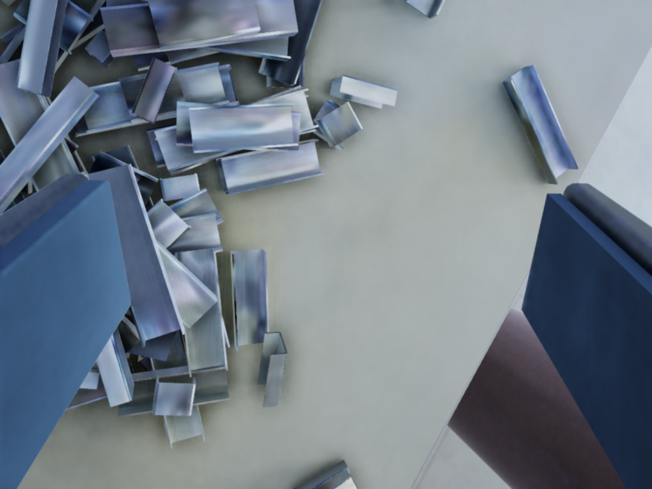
Operator: How long is the metal strip located at (544, 141) from one end to the other in inches? Number only.
Robot: 1.9
Operator: The metal strip located at (544, 141) is how far from the camera in inches? Number only.
Robot: 8.9
